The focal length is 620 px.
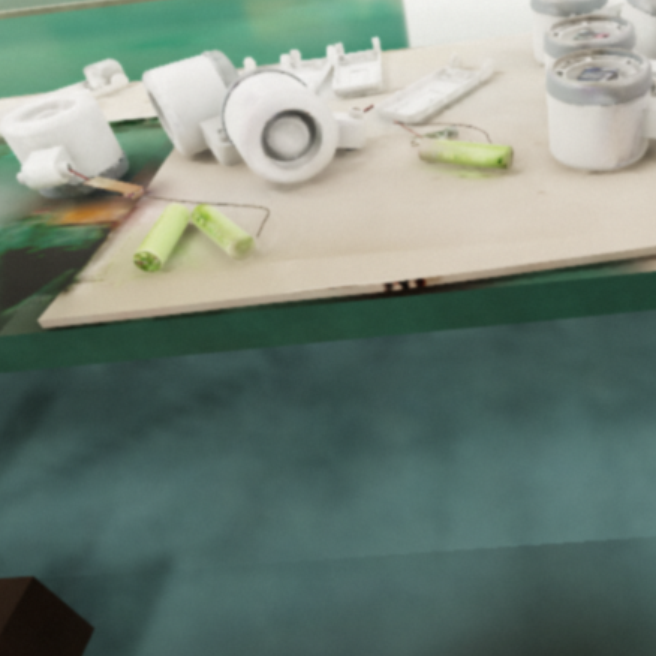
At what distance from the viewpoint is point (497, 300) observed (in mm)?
290

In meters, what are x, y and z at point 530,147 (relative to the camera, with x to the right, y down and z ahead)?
(0.126, -0.113, 0.357)

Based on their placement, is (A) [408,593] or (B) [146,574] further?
(B) [146,574]

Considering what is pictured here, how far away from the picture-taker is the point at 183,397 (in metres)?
1.39

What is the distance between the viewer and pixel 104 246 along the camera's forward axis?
1.284 ft

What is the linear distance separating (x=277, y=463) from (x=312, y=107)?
2.968 feet

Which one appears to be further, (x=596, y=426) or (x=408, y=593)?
(x=596, y=426)

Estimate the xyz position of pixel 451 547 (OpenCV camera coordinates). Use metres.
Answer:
(0.198, 0.333, 0.961)

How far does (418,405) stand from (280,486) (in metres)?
0.27

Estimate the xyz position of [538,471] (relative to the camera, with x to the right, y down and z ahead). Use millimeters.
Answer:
(354, 239, 999)

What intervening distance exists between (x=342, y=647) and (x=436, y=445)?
0.34m

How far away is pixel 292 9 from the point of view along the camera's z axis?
77.7 cm

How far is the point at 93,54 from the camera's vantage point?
2.550ft

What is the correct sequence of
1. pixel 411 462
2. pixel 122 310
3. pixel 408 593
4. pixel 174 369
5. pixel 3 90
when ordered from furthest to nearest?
1. pixel 174 369
2. pixel 411 462
3. pixel 408 593
4. pixel 3 90
5. pixel 122 310

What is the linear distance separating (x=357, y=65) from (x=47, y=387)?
122.1 centimetres

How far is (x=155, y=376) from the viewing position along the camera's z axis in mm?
1468

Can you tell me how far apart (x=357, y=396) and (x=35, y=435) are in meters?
0.64

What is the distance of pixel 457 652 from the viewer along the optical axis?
2.803 feet

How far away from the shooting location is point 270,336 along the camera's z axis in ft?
1.09

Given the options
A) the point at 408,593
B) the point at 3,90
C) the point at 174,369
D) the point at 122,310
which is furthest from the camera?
the point at 174,369

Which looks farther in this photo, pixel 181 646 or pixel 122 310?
pixel 181 646

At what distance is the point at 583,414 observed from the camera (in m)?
1.05

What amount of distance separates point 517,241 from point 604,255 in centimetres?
4.4
